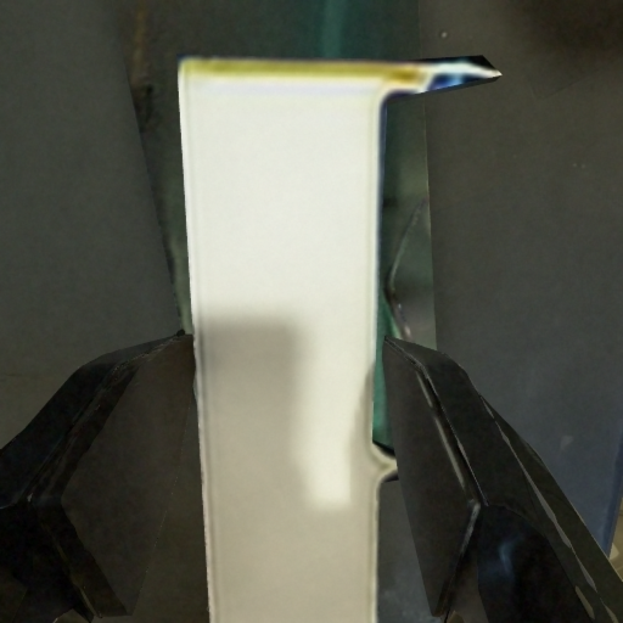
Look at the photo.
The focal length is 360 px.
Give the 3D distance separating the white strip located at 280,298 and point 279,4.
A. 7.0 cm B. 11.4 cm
B
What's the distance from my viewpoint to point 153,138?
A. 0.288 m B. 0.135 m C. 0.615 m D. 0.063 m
B
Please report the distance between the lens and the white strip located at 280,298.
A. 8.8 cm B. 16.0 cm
A
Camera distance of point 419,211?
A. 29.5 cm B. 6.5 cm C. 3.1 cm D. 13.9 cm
D
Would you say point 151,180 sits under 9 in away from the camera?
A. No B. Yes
B
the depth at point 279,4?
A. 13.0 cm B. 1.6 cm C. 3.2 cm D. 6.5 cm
A
